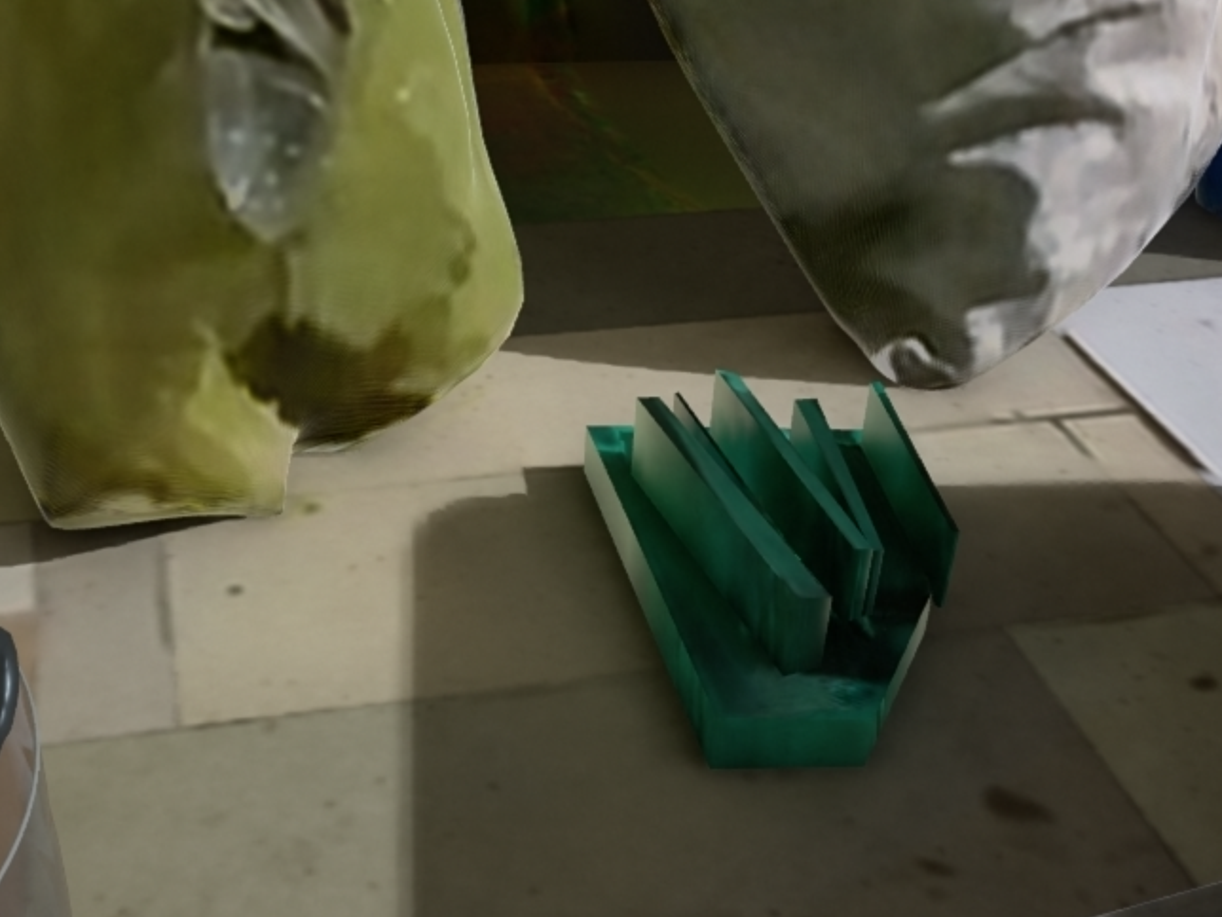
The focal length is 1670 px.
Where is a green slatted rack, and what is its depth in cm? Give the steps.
Pixel: (740, 600)
Opposite edges: (648, 624), (942, 500)
Span in the image = √((942 − 648)² + (624 − 500)²) = 319 px
True span ≈ 14.3 cm
Distance = focal length × true span ÷ span in the image = 1670 × 14.3 ÷ 319 = 74.9 cm
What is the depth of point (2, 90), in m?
0.71
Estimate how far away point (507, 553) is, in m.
0.81
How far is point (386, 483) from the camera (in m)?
0.86
